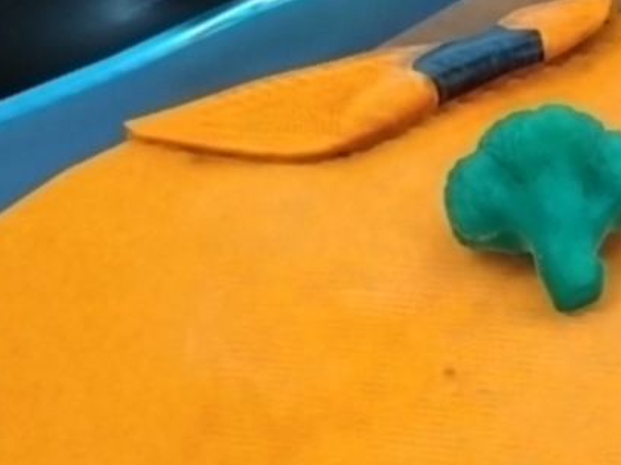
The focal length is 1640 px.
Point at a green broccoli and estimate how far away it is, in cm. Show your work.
Pixel: (567, 161)
Endpoints: (469, 155), (612, 233)
Apparent span = sqrt((612 - 469)^2 + (233 - 155)^2) = 163 px
Actual span ≈ 4.2 cm
Depth = focal length * actual span / apparent span = 1640 * 4.2 / 163 = 42.3 cm
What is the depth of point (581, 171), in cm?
41.4
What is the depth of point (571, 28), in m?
0.521
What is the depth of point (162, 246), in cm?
45.6
